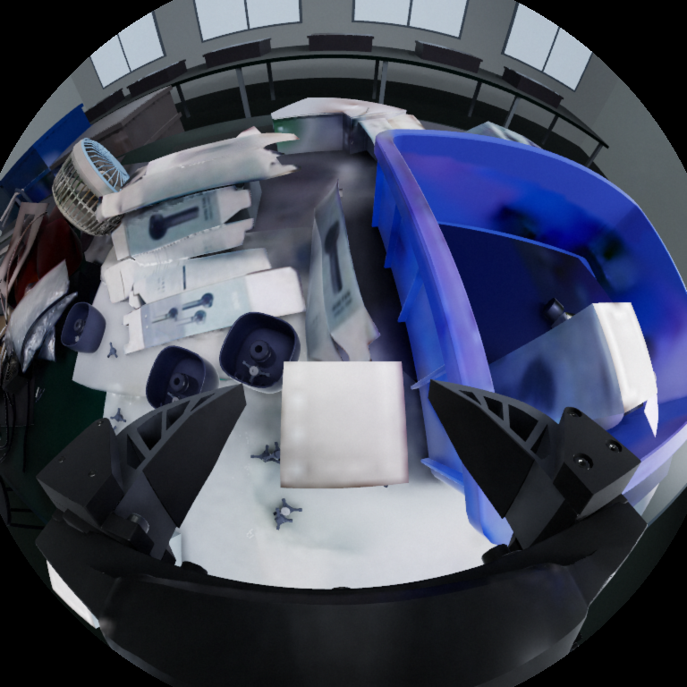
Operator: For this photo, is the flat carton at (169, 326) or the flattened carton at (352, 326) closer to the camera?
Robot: The flattened carton.
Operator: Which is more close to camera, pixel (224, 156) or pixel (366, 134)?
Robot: Pixel (224, 156).
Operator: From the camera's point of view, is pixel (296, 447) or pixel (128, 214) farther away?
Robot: Pixel (128, 214).
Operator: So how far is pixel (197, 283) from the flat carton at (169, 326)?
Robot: 0.078 m.
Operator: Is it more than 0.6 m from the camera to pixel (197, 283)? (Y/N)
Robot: N.
